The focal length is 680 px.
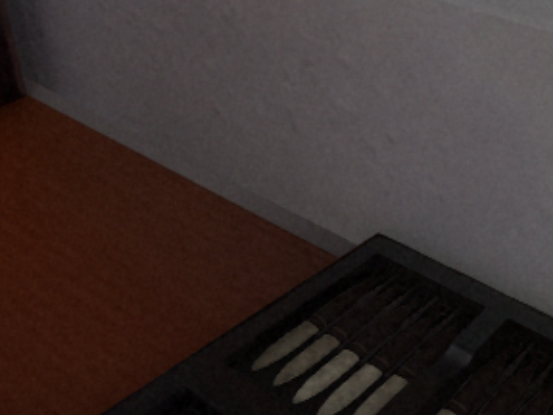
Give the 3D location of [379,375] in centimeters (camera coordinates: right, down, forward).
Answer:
(4.0, 6.6, 26.0)

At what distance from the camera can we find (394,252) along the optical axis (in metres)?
0.320

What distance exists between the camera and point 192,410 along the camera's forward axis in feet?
0.828

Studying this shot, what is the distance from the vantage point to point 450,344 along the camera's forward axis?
26.7 centimetres

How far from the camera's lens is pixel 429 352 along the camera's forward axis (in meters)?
0.267

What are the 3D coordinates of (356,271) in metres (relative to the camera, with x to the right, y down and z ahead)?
(0.037, 0.030, 0.311)

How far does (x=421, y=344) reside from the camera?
0.898ft

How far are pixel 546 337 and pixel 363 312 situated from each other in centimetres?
7.8

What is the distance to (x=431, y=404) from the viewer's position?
243 mm

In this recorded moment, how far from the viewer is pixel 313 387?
0.255 m

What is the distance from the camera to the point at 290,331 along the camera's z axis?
0.282 m

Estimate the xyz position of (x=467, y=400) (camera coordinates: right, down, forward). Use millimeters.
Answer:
(72, 73, 245)

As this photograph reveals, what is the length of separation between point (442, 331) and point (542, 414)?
0.058 m

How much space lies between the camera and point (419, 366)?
261 millimetres
